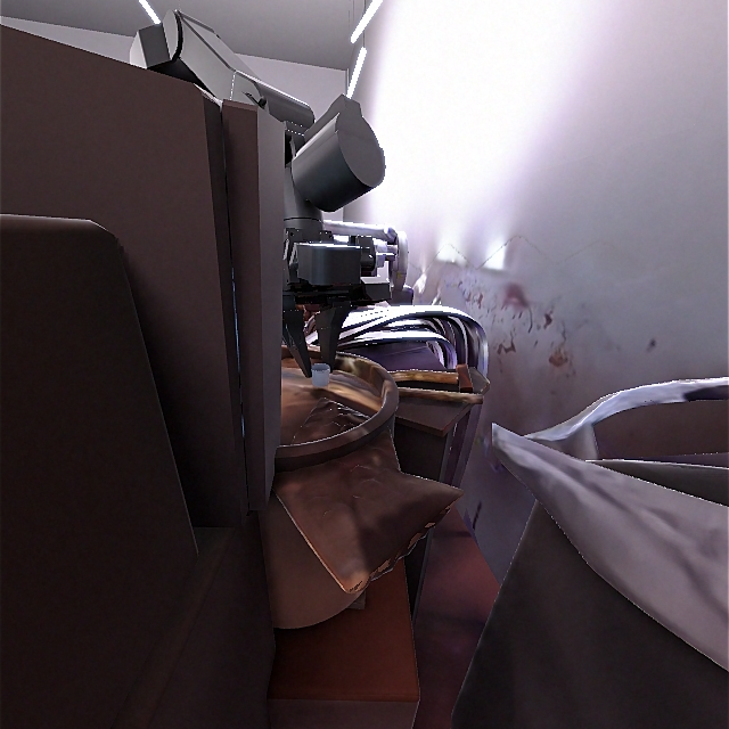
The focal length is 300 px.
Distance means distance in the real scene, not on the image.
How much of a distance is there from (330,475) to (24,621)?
142 millimetres

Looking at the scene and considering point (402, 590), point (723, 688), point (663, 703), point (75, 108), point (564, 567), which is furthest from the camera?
point (402, 590)

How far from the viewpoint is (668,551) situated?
0.224m

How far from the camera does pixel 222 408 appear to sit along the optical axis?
129 millimetres

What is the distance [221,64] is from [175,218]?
335 mm

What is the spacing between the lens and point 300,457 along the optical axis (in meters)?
0.200

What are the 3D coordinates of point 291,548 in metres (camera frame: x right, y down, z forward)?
(-0.060, 0.151, 0.243)

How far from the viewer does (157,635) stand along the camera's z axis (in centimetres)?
12.5

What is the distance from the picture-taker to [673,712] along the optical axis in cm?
20.9

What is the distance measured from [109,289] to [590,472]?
392 millimetres

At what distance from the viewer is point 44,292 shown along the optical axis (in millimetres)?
74

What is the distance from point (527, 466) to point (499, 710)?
39.7cm

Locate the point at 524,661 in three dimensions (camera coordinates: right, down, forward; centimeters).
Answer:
(20.5, 38.0, 37.8)

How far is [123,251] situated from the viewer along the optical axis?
9.7 cm

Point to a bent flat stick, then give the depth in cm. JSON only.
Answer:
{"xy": [463, 371], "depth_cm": 43.8}

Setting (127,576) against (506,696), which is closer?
(127,576)

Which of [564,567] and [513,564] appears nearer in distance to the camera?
[564,567]

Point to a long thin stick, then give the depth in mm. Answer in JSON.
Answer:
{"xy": [425, 393], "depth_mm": 407}

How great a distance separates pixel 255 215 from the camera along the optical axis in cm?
10.1
